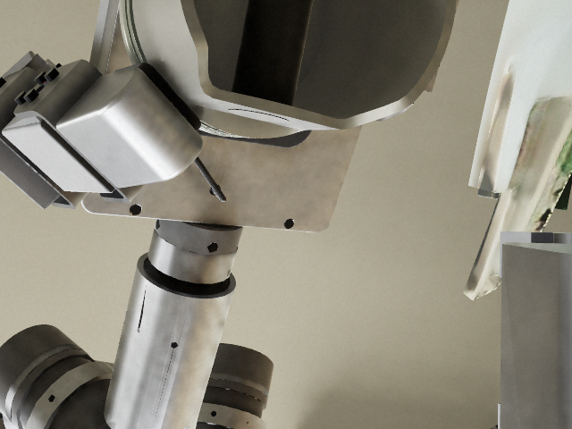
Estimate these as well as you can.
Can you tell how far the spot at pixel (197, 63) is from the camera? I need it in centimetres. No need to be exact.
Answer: 14 cm
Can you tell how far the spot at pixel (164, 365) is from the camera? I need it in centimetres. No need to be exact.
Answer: 32 cm
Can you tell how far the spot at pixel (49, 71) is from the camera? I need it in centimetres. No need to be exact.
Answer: 18 cm
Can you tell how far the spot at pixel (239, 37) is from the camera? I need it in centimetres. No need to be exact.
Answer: 19 cm
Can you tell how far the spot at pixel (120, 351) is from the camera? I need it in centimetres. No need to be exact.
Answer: 34 cm
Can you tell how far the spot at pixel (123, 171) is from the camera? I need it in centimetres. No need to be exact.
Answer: 17 cm
